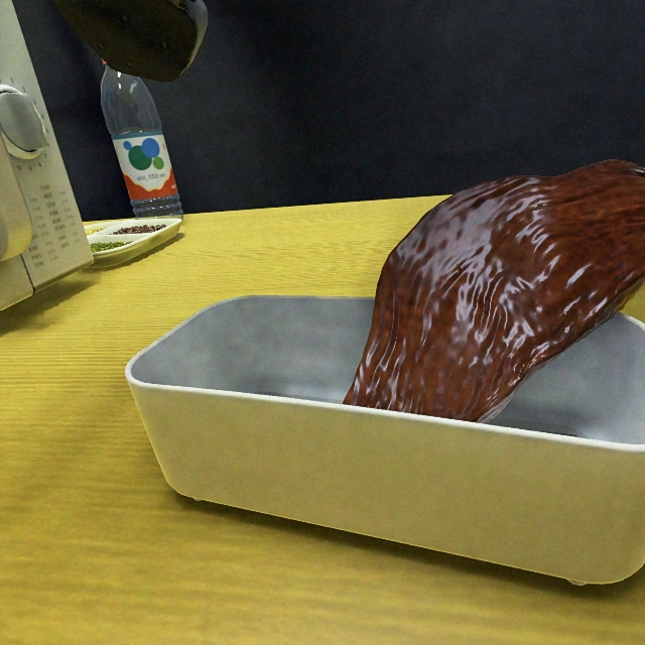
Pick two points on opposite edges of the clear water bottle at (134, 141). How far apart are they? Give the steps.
Real size ≈ 6.3 cm
Edge pixels: (114, 148), (163, 133)
Size in pixels = sqrt((163 - 114)^2 + (148 - 133)^2) = 51 px
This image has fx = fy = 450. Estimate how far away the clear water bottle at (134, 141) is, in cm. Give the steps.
Depth = focal length * real size / size in pixels = 450 * 6.3 / 51 = 55.6 cm
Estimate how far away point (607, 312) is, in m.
0.13
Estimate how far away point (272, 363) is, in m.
0.20
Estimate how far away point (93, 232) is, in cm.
56.1
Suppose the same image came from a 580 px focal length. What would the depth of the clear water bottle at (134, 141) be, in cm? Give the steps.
Depth = focal length * real size / size in pixels = 580 * 6.3 / 51 = 71.6 cm
